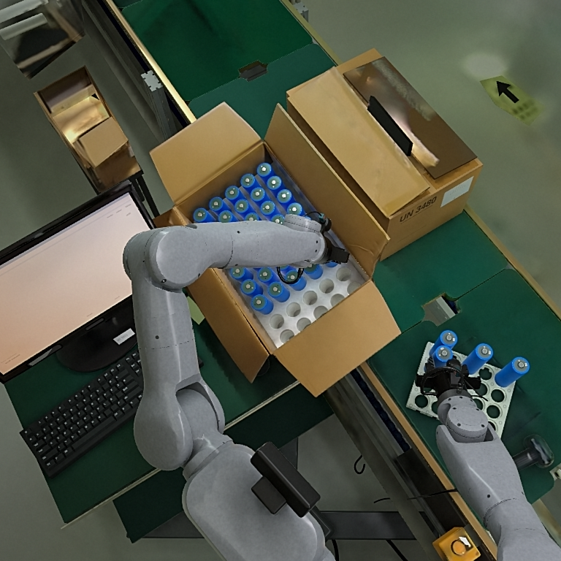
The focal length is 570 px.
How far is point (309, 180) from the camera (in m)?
1.337
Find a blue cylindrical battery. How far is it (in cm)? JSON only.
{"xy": [510, 369], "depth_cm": 130.9}
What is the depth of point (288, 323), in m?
1.412
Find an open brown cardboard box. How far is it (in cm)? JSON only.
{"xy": [337, 337], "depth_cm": 125.5}
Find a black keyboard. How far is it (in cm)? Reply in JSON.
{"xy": [101, 404], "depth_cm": 143.4}
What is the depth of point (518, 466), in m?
1.290
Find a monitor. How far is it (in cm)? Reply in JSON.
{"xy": [22, 305], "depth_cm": 128.2}
